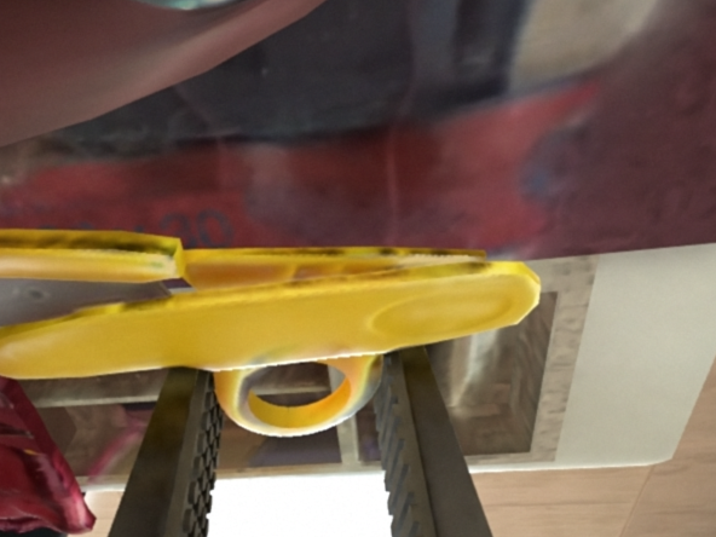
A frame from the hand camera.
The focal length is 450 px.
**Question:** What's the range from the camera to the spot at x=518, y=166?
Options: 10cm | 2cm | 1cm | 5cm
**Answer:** 10cm

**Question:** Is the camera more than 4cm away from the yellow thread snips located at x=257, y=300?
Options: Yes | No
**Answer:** Yes

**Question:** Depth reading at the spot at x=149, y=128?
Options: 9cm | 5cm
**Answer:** 9cm

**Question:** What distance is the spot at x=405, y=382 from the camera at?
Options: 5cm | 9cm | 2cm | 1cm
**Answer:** 9cm

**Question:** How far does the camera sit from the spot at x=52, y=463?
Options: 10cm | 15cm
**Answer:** 15cm

